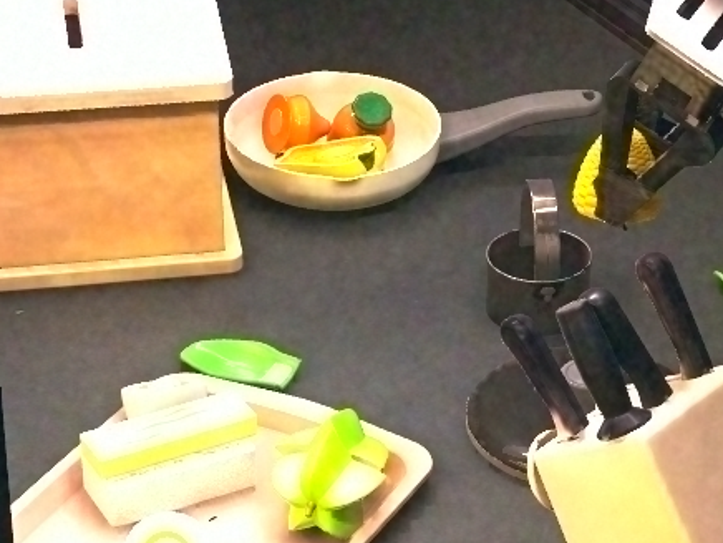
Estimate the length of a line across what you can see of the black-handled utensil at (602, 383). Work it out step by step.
Physical size ≈ 5.7 cm
Edges: (564, 305), (628, 434)
Apparent size = sqrt((628 - 564)^2 + (434 - 305)^2) = 144 px
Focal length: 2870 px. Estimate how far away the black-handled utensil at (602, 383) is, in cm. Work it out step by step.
Depth = focal length * physical size / apparent size = 2870 * 5.7 / 144 = 113.6 cm
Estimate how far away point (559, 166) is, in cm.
157.9
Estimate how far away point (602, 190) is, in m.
1.23
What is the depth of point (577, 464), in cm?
115.5
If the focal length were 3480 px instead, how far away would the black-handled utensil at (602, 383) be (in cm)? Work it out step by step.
Depth = focal length * physical size / apparent size = 3480 * 5.7 / 144 = 137.8 cm
